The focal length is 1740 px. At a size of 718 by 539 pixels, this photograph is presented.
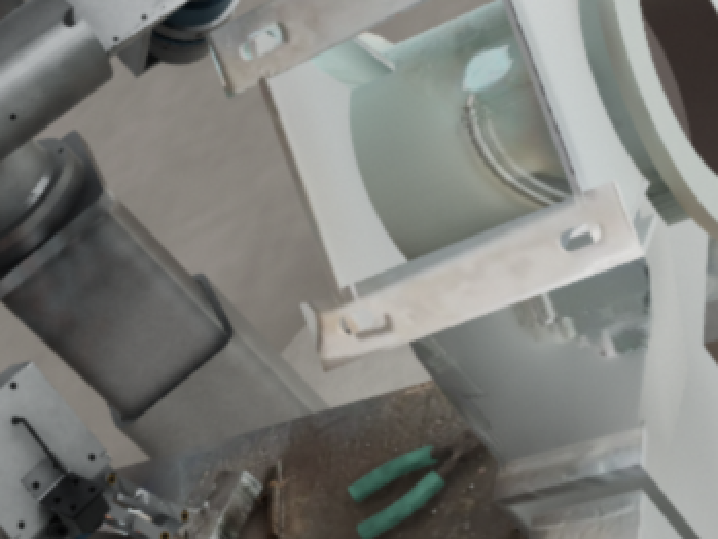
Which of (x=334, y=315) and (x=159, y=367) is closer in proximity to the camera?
(x=334, y=315)

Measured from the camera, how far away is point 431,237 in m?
0.996

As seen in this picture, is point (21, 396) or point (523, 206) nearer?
point (523, 206)

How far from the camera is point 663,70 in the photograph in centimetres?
104.1

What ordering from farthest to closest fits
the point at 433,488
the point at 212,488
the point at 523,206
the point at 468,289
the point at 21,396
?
1. the point at 212,488
2. the point at 433,488
3. the point at 21,396
4. the point at 523,206
5. the point at 468,289

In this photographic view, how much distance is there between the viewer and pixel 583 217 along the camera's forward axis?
865 mm

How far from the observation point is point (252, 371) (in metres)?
1.598

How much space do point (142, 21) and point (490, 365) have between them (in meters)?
0.340

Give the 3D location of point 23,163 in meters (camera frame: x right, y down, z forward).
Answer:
(-0.285, -0.090, 1.473)

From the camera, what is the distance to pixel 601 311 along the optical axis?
931mm

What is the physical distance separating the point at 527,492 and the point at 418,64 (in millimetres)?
251

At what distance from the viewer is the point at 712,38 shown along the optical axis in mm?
1036

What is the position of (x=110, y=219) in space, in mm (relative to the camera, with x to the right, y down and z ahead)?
(-215, -44, 1500)

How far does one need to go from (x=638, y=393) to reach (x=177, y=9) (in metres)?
0.433

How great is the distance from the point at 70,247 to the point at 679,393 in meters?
0.676

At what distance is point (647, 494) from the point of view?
927 millimetres

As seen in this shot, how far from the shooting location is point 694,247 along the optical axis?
1.095 metres
